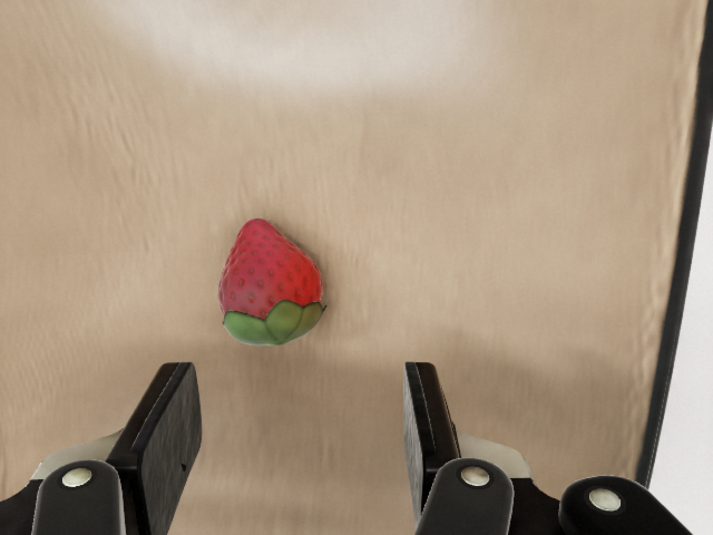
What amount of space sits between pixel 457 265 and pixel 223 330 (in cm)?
8.5

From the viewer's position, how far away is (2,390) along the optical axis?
0.227 m

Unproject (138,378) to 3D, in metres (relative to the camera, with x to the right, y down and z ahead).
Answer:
(-0.075, 0.038, 0.234)

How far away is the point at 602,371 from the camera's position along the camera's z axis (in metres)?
0.170

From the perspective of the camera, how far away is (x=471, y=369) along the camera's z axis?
0.199 meters

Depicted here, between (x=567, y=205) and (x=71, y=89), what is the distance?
14.3 centimetres

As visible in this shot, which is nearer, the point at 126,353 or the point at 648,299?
the point at 648,299

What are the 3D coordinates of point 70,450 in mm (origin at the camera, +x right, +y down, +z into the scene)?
(-51, 33, 122)

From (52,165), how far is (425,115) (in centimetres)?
11.5

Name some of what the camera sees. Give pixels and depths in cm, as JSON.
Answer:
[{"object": "strawberry", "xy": [290, 293], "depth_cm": 19.2}]

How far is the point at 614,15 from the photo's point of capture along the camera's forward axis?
14.0 centimetres

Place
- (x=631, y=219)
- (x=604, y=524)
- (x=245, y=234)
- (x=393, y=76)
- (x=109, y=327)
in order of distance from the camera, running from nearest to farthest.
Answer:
(x=604, y=524) < (x=631, y=219) < (x=393, y=76) < (x=245, y=234) < (x=109, y=327)

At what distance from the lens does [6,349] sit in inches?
8.82

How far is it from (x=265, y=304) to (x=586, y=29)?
106 millimetres

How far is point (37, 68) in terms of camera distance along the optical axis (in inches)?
7.61

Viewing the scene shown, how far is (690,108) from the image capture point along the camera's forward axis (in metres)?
0.138

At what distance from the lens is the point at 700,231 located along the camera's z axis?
20.1 centimetres

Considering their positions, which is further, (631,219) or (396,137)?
(396,137)
